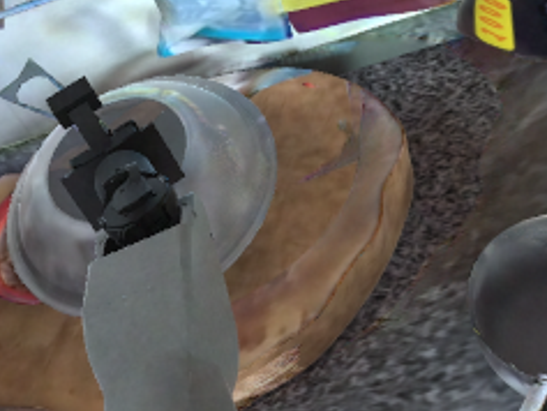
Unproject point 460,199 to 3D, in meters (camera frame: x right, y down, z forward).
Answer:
(0.203, -0.006, 1.061)

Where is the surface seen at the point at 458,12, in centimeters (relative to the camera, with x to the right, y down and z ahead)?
(21.8, -22.9, 114.6)

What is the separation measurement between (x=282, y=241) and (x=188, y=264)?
31.1cm

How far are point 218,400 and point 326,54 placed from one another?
2.090 feet

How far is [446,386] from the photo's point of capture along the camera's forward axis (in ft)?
3.101

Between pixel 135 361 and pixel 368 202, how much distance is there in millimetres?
408

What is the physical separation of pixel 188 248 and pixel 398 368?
1.130 feet

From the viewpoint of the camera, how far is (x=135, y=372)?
648 mm

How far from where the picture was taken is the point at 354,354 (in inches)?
38.98

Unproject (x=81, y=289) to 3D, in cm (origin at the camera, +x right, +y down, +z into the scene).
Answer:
(-19.7, 8.6, 96.9)

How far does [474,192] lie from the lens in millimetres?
1062

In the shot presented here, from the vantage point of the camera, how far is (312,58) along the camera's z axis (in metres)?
1.183

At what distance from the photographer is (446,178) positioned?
3.548 ft

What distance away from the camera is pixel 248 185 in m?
0.984

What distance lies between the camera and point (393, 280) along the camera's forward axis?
1026 mm

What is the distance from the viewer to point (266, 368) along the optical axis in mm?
949
